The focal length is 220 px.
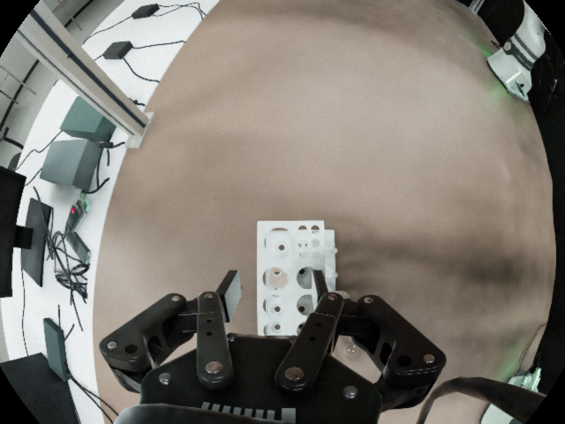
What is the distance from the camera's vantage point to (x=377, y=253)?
31.6cm

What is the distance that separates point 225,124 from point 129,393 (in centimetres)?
58.1

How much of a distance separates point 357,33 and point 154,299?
73.3 cm

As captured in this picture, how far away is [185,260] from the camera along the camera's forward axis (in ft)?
1.054

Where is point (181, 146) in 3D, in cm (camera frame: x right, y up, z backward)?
(-18.2, 11.8, -35.8)

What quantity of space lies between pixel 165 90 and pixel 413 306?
638 millimetres

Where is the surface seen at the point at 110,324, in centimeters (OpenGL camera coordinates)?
(-33.2, -21.8, -29.9)

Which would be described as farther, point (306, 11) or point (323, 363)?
point (306, 11)

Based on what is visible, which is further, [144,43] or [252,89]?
[144,43]

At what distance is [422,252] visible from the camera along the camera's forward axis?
1.028 feet

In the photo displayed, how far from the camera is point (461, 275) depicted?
302mm

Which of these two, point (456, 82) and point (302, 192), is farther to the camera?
point (456, 82)

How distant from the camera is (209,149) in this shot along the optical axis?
355 millimetres

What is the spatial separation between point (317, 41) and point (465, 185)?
448mm

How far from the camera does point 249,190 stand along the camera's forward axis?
0.339 meters

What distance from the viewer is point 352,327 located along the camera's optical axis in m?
0.101

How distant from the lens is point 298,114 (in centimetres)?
36.3

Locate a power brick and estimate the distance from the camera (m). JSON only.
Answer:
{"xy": [122, 47], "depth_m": 0.409}
